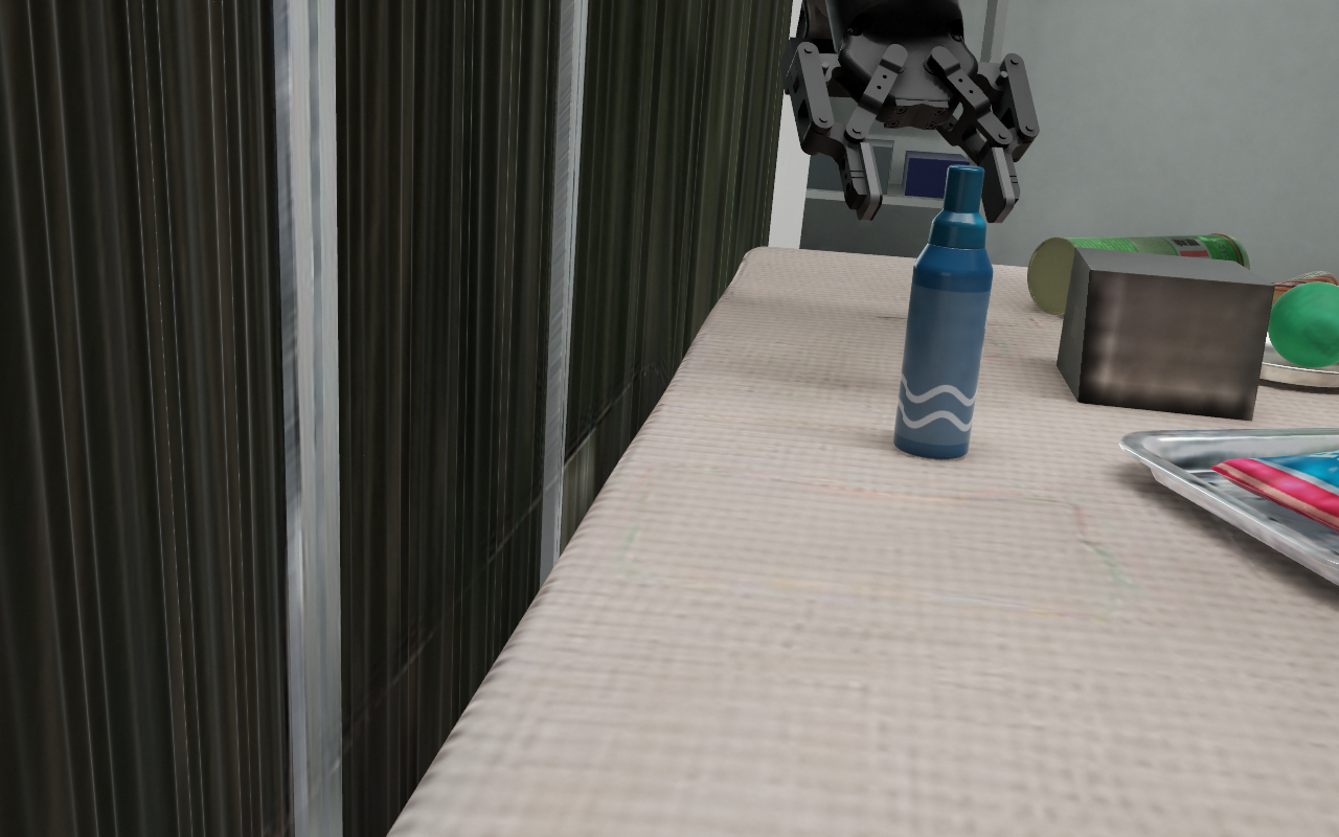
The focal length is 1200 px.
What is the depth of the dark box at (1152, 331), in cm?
77.6
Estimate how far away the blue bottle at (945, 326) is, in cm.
61.7
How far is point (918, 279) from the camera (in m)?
0.610
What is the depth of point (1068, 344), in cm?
80.4
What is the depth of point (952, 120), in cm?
69.8
